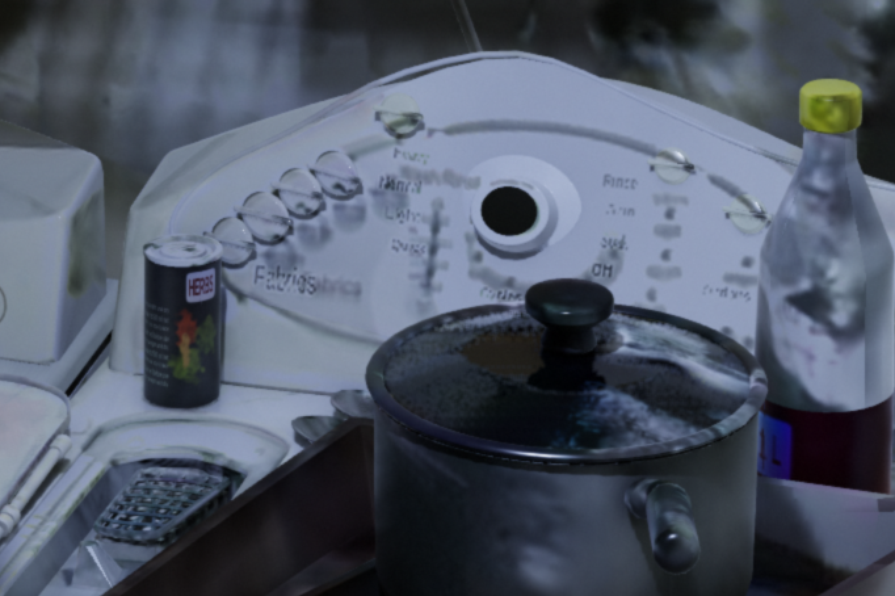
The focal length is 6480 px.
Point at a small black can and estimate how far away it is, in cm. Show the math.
Pixel: (190, 380)
Opposite edges: (183, 233), (183, 408)
Size in pixels = 408 - 233 = 175 px
Physical size ≈ 9.6 cm
Distance from the camera = focal length * physical size / size in pixels = 6480 * 9.6 / 175 = 355.5 cm
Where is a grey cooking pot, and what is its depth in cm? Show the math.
Pixel: (438, 562)
Opposite edges: (375, 528), (754, 538)
Size in pixels = sqrt((754 - 375)^2 + (538 - 528)^2) = 379 px
Physical size ≈ 18.6 cm
Distance from the camera = focal length * physical size / size in pixels = 6480 * 18.6 / 379 = 318.0 cm
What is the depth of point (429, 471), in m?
3.128
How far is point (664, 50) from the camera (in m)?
3.905
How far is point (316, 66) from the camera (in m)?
3.937
